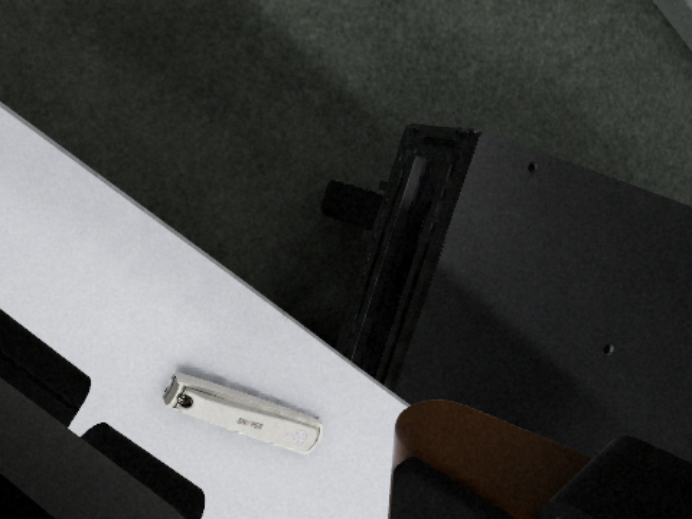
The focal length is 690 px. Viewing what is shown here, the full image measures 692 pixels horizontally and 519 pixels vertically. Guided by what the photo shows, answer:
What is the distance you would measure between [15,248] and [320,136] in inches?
28.87

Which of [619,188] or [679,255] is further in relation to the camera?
[679,255]

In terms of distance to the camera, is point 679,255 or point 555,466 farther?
point 679,255

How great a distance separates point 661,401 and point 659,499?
69.6cm

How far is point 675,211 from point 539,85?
0.443 metres

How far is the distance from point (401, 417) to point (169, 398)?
0.161 meters

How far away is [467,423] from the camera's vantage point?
0.362ft

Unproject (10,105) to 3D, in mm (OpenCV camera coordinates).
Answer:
(-391, -179, 789)

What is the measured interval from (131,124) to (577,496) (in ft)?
2.740

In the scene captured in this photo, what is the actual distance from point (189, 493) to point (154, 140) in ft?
2.596

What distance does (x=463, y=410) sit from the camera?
11.4 centimetres

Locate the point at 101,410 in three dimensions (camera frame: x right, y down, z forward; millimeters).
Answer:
(-91, 56, 254)

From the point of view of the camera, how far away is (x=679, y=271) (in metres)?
0.685

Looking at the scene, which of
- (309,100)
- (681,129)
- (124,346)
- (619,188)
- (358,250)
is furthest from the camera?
(681,129)

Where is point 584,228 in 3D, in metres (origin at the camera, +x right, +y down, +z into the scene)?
(0.213, -0.028, 0.630)

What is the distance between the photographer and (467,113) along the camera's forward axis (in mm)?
1018

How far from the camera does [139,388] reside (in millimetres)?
258

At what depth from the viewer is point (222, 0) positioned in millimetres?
853

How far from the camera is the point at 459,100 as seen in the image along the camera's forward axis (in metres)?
1.008

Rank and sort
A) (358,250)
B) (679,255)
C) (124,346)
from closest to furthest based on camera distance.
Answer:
(124,346) → (679,255) → (358,250)

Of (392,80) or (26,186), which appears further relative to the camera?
(392,80)

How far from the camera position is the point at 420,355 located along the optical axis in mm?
595

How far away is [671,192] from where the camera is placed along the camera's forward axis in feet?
3.926
